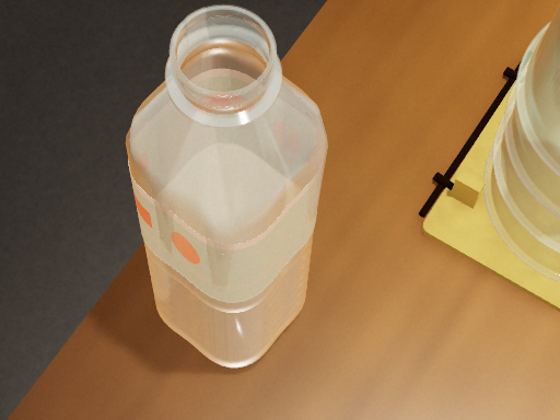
**Find the depth of the clear plastic bottle at x=251, y=210.
A. 41.0 centimetres B. 28.5 centimetres C. 58.9 centimetres**
A.

**What is the distance between the yellow cup holder at x=475, y=236 and the clear plastic bottle at x=251, y=210, measured point to point?
A. 12.1 centimetres B. 20.0 centimetres**
B.

**The spot at x=142, y=41 from the spot at x=66, y=224, distance?
A. 10.3 centimetres B. 14.8 centimetres**
B.

**What is the distance between the camera and the spot at x=119, y=162?
A. 87.8 centimetres B. 131.6 centimetres C. 58.7 centimetres**
A.

**The spot at x=66, y=243 — depth?
A. 60.0 centimetres B. 172.9 centimetres C. 121.5 centimetres D. 85.4 centimetres**
D.

**how far away is the yellow cup holder at x=475, y=236 from the camera in this shot
A. 32.5 centimetres B. 58.5 centimetres**
B.

**Is the spot at x=66, y=224 nearer to the point the photo was taken from than the spot at x=533, y=278?
A. No B. Yes**
A.

